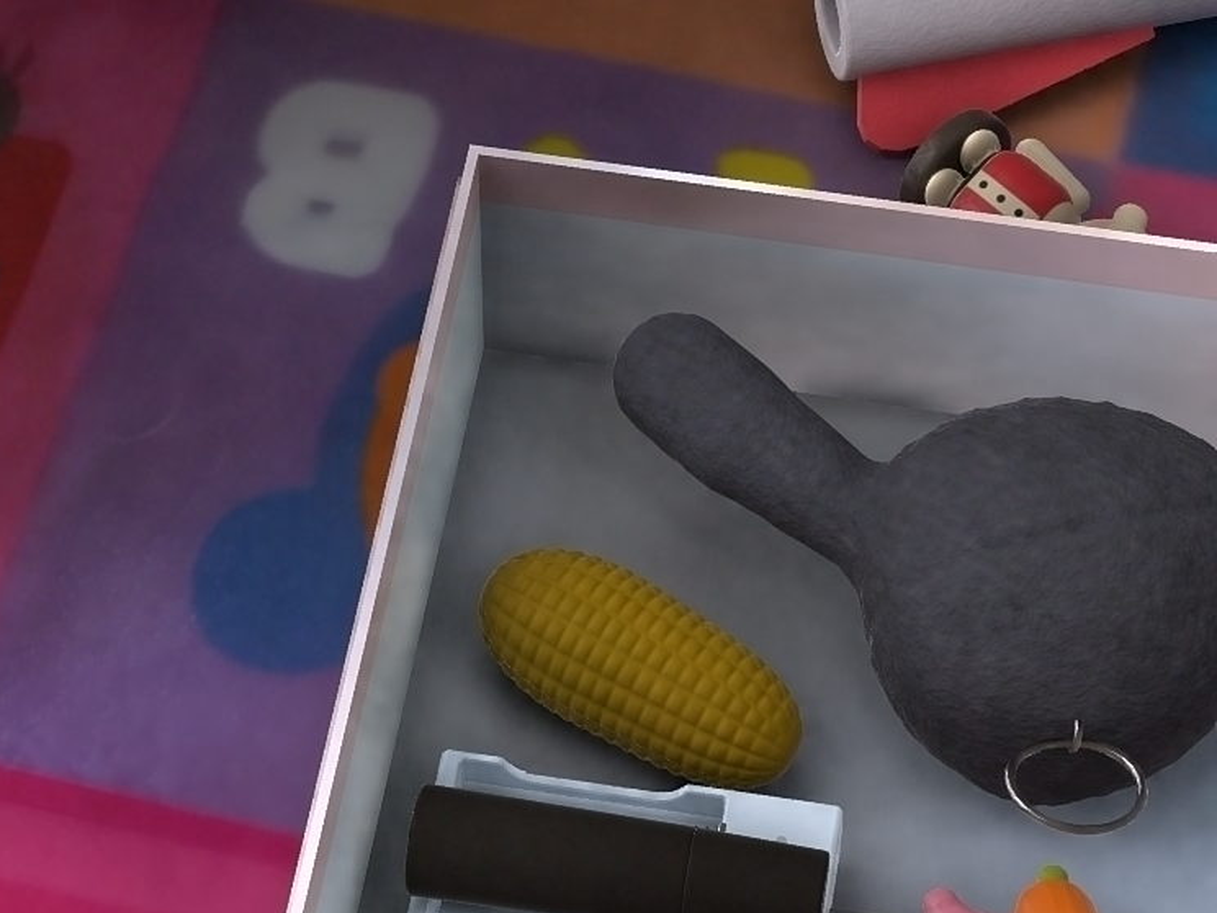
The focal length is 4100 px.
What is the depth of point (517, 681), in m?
0.778
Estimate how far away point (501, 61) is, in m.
0.880
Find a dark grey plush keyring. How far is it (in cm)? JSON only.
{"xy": [1032, 568], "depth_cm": 72.5}
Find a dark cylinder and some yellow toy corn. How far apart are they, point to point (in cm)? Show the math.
Dark cylinder: pixel (579, 872), depth ≈ 73.0 cm
Yellow toy corn: pixel (676, 714), depth ≈ 76.2 cm
Difference in the image plane ≈ 3.4 cm
Depth difference = 76.2 − 73.0 = 3.2 cm
Straight-line distance = √(difference in the image plane² + depth difference²) = √(3.4² + 3.2²) = 4.7 cm
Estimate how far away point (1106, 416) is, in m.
0.751
